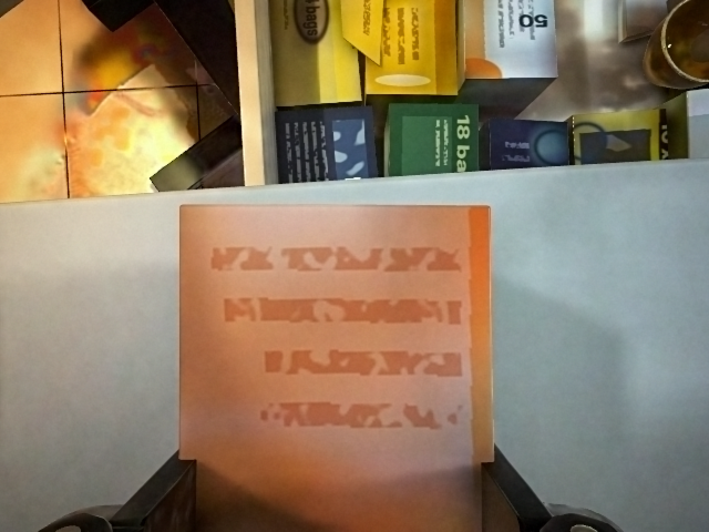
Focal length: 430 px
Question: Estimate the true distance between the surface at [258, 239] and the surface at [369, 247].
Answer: 0.024 m

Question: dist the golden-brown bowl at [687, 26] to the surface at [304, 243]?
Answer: 0.461 m

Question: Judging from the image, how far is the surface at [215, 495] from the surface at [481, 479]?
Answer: 0.058 m

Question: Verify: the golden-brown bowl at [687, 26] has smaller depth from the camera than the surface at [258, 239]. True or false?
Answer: false

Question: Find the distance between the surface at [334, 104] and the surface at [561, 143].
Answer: 0.178 m

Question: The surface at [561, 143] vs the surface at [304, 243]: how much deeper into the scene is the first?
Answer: 0.239 m

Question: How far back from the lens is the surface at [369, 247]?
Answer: 0.094 m

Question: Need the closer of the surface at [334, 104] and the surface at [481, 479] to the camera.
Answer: the surface at [481, 479]

